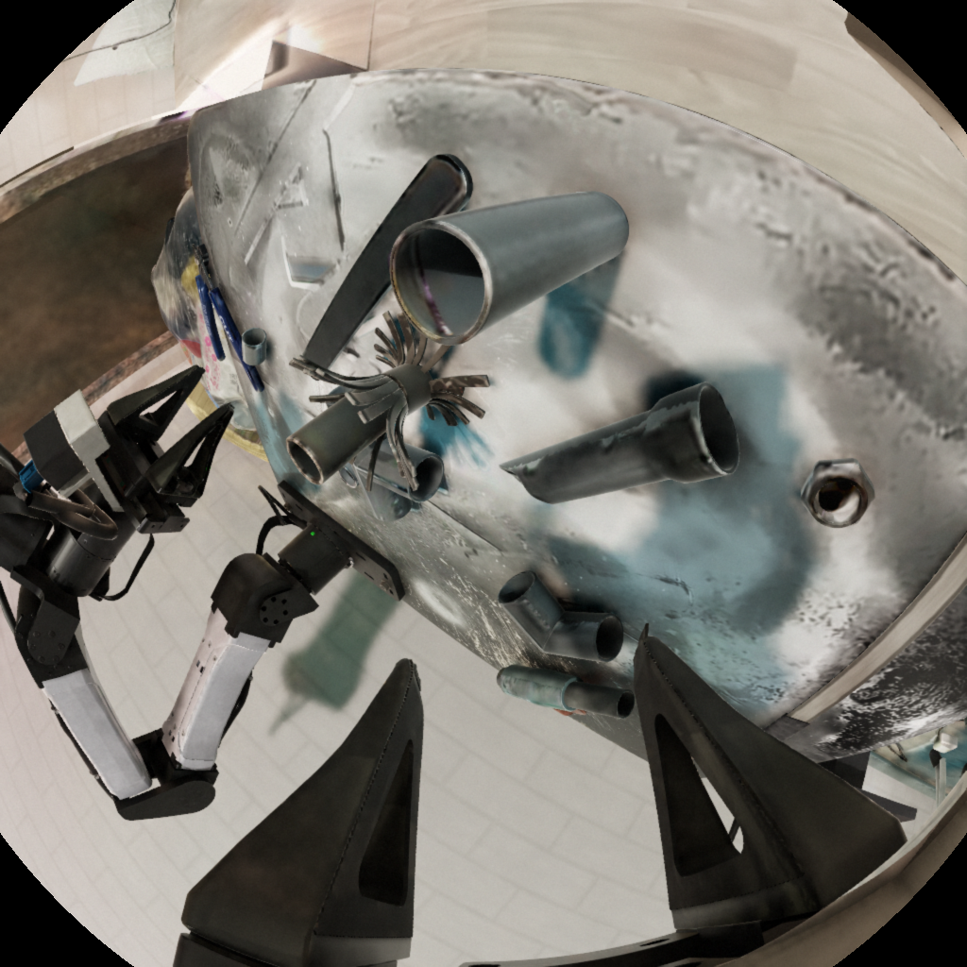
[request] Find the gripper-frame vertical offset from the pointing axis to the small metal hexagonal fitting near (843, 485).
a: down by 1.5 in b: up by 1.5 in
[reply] b
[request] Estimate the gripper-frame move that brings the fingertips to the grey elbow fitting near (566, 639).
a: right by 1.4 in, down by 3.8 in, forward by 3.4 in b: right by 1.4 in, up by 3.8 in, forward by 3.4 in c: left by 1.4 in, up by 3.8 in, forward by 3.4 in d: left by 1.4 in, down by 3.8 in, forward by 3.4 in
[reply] a
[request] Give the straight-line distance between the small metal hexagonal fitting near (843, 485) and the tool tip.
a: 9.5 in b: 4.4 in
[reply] b
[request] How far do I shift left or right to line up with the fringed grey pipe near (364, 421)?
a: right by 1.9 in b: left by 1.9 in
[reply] b
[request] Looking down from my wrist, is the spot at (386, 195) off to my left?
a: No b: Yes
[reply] b
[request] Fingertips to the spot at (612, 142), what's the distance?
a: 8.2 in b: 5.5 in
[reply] b
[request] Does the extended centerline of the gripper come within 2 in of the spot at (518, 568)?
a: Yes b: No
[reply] b
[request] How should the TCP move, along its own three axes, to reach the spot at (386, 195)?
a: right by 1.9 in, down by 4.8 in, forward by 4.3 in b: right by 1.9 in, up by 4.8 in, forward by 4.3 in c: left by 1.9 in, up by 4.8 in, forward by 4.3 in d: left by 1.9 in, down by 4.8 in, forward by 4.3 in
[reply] c
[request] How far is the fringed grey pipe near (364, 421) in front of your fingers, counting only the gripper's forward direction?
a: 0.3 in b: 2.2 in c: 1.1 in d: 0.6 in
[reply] b
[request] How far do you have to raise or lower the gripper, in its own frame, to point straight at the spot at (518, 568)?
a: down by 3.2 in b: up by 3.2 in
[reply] a
